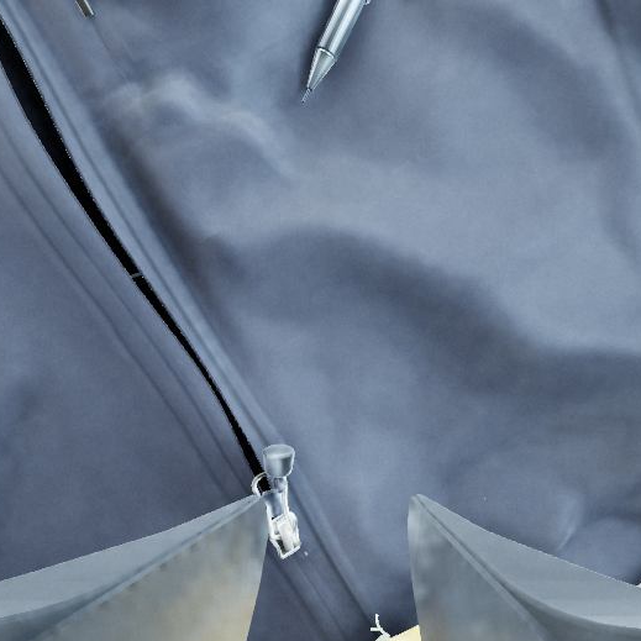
**Question:** The mechanical pencil located at 321,57 is how far from the camera? Tell me briefly.
**Answer:** Looks like 147 millimeters.

**Question:** Camera-to-surface at 387,240 range? Tell me briefly.
**Answer:** Looks like 149 millimeters.

**Question:** how far is the surface at 88,429 away from the gripper tips
Tell me briefly.
**Answer:** It's 94 millimeters.

**Question:** Which direction and how far sideways to align the fingertips with the mechanical pencil located at 321,57? Reply in plain English.
**Answer:** Roughly 6 millimeters to the left for the mechanical pencil located at 321,57.

